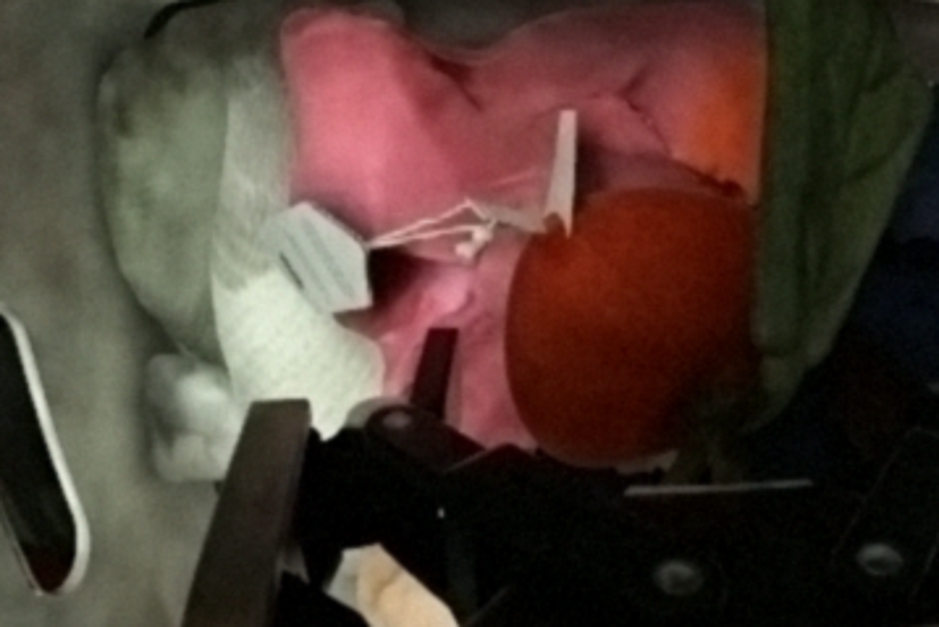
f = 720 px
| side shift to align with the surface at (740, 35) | Right: 1.1 in. |
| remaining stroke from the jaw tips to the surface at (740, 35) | 1.1 in. |
